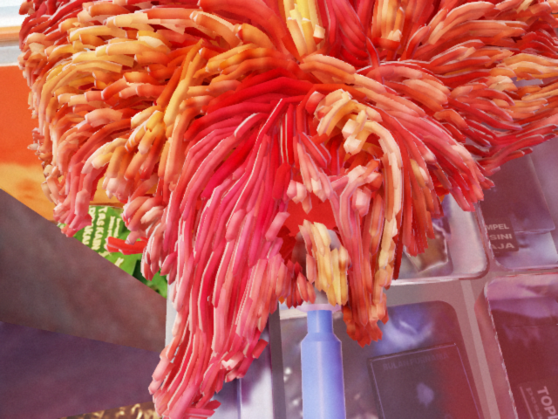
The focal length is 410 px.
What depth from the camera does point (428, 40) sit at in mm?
78

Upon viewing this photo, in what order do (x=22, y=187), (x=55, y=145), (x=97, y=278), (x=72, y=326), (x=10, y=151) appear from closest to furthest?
(x=55, y=145)
(x=72, y=326)
(x=97, y=278)
(x=10, y=151)
(x=22, y=187)

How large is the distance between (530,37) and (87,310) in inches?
15.18

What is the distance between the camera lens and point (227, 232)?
0.07 m

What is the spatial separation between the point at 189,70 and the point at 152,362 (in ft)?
1.83

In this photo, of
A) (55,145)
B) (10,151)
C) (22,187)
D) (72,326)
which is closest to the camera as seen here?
(55,145)

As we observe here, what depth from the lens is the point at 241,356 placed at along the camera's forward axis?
0.09 metres

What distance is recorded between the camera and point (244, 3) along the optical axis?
0.232ft

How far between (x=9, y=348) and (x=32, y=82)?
0.23m

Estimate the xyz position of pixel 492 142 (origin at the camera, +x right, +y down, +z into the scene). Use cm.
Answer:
(4.9, -1.5, 9.4)

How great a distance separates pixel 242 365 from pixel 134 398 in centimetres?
72.8

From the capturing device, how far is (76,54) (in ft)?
0.26

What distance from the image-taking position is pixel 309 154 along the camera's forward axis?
7.2 centimetres

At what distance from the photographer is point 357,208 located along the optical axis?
0.243 feet

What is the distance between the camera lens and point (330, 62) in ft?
0.23

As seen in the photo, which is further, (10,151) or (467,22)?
(10,151)

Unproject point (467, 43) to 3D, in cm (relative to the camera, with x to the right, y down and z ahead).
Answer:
(3.7, -3.2, 8.0)

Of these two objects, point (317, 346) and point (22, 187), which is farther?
point (22, 187)

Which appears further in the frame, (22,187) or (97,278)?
(22,187)

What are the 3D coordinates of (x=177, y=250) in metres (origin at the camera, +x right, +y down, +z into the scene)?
(-0.020, 0.008, 0.079)

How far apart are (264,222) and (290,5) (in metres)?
0.04

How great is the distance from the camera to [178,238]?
7.9 cm
